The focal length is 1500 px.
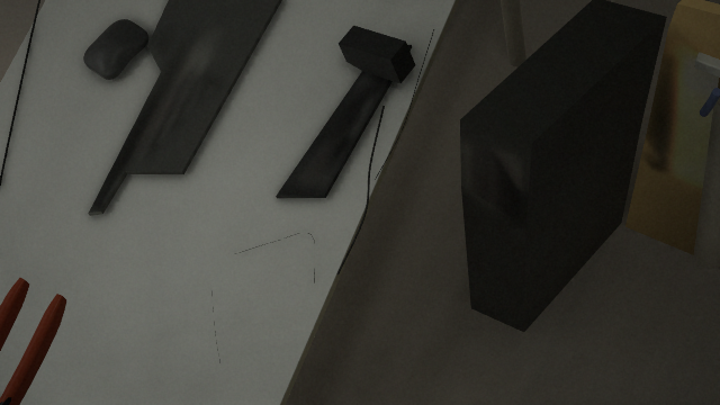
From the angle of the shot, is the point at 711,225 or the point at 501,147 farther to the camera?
the point at 711,225

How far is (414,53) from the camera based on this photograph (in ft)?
7.660

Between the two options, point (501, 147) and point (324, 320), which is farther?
point (324, 320)

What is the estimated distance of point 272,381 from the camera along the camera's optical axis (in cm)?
215.7

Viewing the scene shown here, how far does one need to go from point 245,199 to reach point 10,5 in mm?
1324

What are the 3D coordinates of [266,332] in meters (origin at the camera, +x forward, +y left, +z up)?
(2.188, 0.137, -0.190)

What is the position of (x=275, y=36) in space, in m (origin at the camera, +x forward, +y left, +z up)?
(2.386, 0.135, 0.265)

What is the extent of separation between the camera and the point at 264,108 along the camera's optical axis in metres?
2.337

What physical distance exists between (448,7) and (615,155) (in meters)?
0.399

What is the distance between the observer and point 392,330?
2922 mm

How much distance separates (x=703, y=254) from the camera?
9.264ft

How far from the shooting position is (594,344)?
9.344ft

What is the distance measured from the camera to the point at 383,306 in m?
2.945

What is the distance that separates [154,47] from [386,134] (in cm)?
41.2

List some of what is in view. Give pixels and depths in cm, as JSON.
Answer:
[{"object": "mouse", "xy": [115, 45], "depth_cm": 238.1}, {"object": "dark grey bracket", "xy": [340, 138], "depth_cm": 228.2}, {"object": "grey angular plate", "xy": [207, 32], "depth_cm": 239.3}]

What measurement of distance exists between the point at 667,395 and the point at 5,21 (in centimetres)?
166.5

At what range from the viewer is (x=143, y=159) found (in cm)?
231.9

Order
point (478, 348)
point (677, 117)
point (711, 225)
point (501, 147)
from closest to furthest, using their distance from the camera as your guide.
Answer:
point (501, 147)
point (677, 117)
point (711, 225)
point (478, 348)
